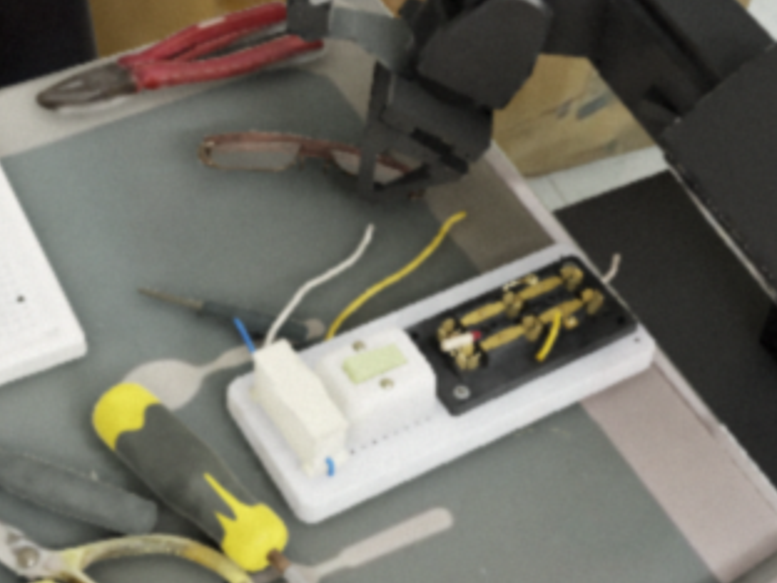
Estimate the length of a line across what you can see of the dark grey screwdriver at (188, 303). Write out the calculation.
Actual size ≈ 8.6 cm
Edges: (137, 290), (273, 325)
Size in the image = √((273 − 137)² + (325 − 290)²) = 140 px
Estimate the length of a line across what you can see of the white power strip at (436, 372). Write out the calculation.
Actual size ≈ 22.1 cm
Edges: (259, 456), (611, 291)
Size in the image = √((611 − 259)² + (456 − 291)²) = 389 px
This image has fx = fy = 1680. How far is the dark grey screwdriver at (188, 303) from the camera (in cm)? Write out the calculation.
Depth = focal length × actual size / size in the image = 1680 × 8.6 / 140 = 103.2 cm
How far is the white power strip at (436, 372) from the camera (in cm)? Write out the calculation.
Depth = focal length × actual size / size in the image = 1680 × 22.1 / 389 = 95.4 cm
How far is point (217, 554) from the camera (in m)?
0.857
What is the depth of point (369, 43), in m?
0.964
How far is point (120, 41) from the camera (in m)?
1.951
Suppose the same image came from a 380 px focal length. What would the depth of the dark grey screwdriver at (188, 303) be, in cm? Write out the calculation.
Depth = focal length × actual size / size in the image = 380 × 8.6 / 140 = 23.3 cm
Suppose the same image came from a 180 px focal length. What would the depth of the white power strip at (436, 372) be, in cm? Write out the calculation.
Depth = focal length × actual size / size in the image = 180 × 22.1 / 389 = 10.2 cm
